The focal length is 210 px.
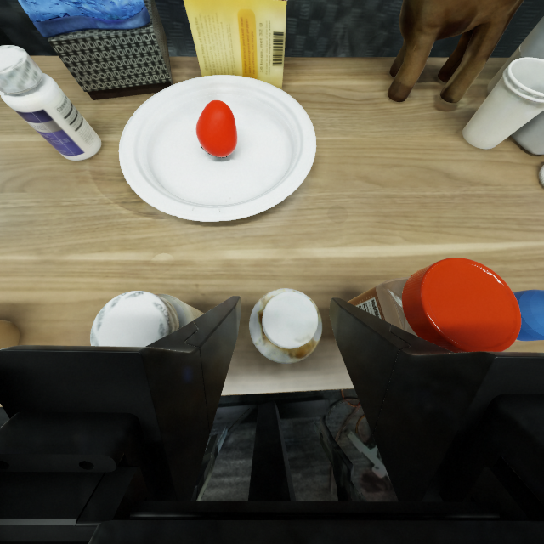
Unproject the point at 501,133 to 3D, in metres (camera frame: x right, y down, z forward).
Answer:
(0.267, -0.161, 0.245)

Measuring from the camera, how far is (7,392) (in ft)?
0.128

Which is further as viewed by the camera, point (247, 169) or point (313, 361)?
point (247, 169)

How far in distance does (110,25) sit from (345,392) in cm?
139.4

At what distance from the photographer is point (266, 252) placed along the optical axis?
214 mm

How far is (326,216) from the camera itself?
230 millimetres

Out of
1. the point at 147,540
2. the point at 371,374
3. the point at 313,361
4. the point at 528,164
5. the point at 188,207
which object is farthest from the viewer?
the point at 528,164

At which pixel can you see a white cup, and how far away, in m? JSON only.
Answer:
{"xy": [518, 108], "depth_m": 0.220}

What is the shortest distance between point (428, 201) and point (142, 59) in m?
0.376

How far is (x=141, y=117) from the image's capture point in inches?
9.63

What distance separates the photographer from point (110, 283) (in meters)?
0.200

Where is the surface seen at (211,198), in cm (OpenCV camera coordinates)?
(-6.7, -8.1, 23.3)

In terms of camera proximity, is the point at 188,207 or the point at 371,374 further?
the point at 188,207

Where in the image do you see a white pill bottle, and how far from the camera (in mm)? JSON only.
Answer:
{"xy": [63, 129], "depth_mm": 215}

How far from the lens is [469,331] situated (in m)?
0.089

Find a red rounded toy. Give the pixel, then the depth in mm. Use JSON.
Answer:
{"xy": [211, 122], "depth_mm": 212}

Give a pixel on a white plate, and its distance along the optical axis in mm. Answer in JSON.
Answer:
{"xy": [203, 193], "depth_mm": 235}

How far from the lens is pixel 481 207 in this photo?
23.8cm

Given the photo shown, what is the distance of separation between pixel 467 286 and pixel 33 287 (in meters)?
0.327

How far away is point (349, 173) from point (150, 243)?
0.236 metres

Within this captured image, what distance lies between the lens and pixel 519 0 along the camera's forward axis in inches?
8.47

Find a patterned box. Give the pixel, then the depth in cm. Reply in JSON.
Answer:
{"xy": [103, 61], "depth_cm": 24.7}
